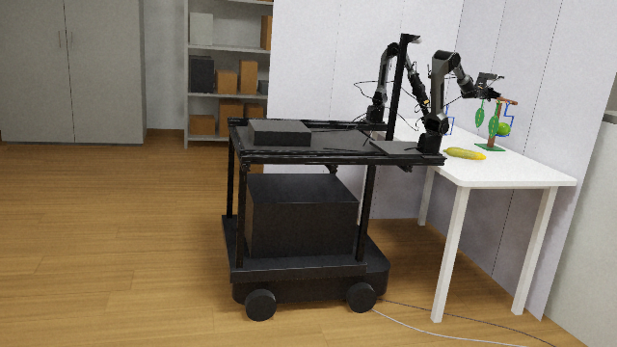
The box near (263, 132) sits 198 cm from the camera.
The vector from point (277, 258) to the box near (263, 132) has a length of 59 cm.
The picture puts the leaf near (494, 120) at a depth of 225 cm.
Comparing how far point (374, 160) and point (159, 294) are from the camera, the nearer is point (374, 160).
